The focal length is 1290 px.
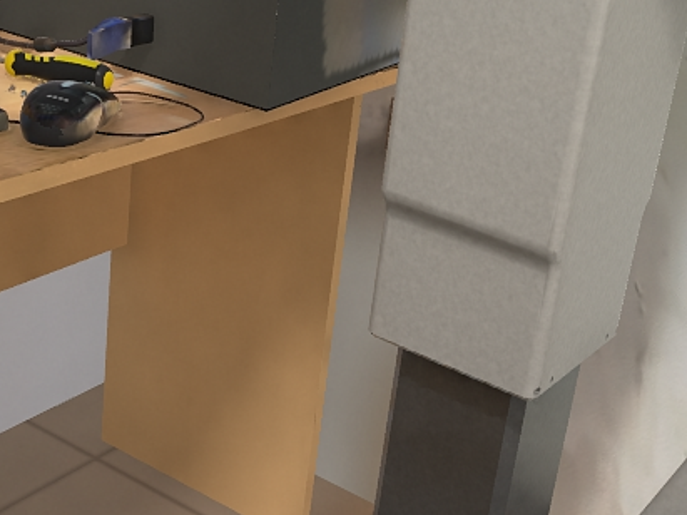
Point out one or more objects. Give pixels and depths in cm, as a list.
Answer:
- black cable (39, 45): 117.3 cm

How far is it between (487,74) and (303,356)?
853mm

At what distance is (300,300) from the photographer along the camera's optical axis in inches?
66.48

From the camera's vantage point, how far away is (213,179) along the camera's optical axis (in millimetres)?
1718

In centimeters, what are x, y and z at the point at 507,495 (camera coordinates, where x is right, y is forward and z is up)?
(13.4, 105.9, -19.5)

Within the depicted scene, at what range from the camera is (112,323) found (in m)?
1.91

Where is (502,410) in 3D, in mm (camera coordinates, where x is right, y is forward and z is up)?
(126, 1027, -122)

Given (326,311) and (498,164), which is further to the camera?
(326,311)

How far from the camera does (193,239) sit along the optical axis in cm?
177.0

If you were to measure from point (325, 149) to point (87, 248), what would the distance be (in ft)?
1.29

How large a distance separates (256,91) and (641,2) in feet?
1.31

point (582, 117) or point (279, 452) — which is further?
point (279, 452)

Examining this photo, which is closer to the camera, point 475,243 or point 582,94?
point 582,94

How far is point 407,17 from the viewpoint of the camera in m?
0.94

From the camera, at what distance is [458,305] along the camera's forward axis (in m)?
1.00

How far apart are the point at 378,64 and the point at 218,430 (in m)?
0.71

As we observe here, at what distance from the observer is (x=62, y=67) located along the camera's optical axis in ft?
3.77

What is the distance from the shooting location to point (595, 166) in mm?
933
